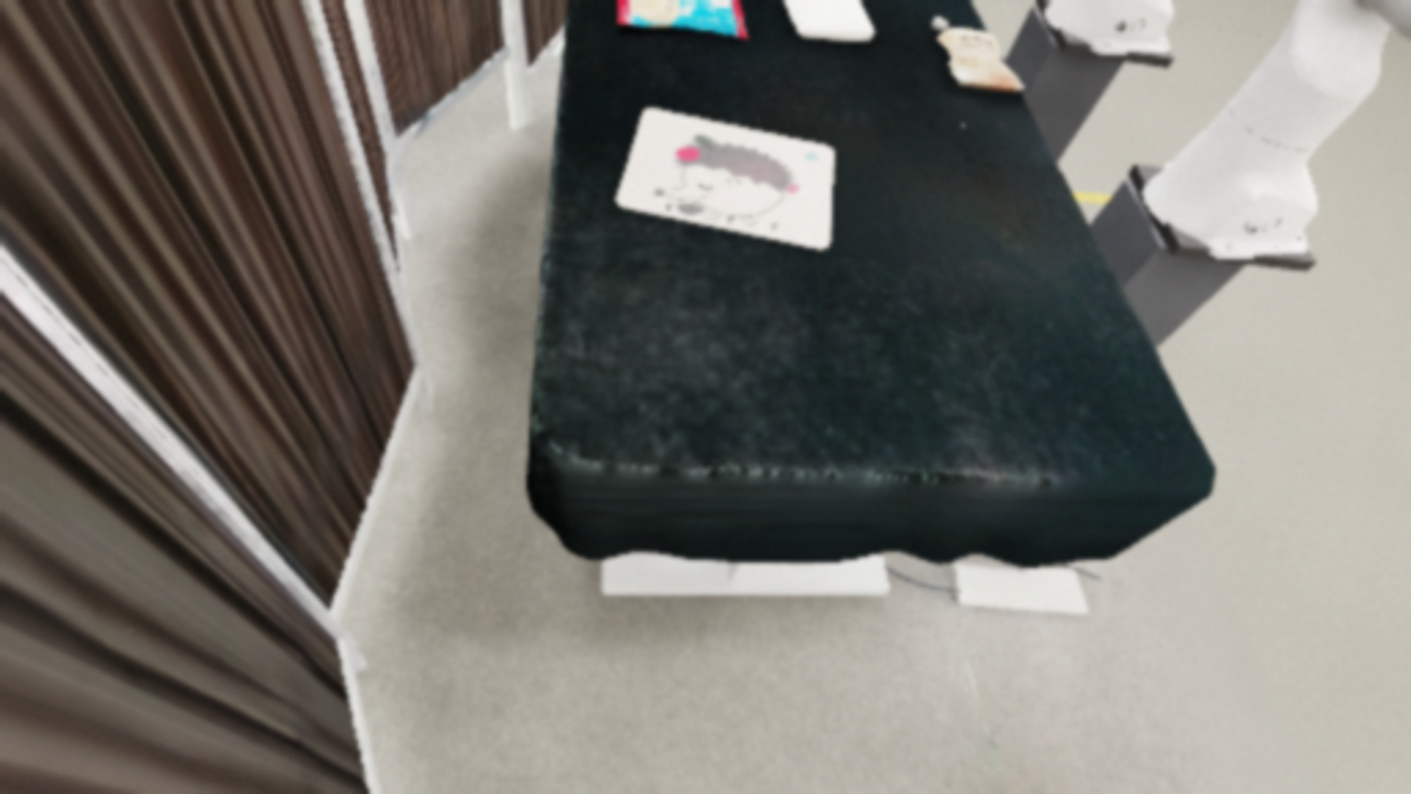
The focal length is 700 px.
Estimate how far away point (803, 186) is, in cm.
89.2
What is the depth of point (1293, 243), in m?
0.95
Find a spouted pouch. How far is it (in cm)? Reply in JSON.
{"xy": [971, 62], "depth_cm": 109.5}
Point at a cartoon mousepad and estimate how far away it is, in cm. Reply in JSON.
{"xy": [789, 186], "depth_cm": 88.7}
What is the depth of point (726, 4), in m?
1.07
